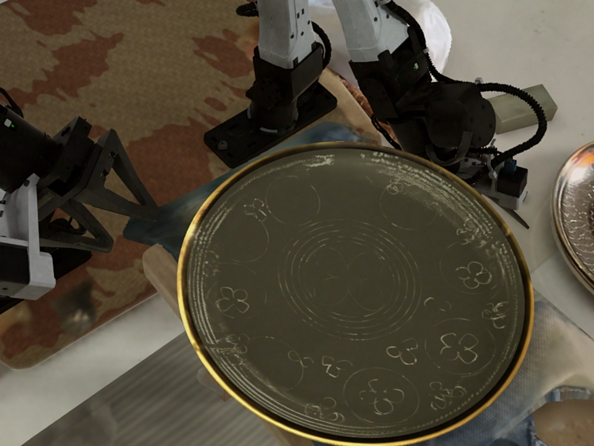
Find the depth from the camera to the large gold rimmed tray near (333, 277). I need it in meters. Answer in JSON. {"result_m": 0.848}
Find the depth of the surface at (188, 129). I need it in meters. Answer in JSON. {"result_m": 1.240}
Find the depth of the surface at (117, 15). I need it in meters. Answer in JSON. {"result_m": 1.360}
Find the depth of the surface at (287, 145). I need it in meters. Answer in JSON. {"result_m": 0.977}
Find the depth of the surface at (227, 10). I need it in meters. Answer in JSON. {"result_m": 1.386}
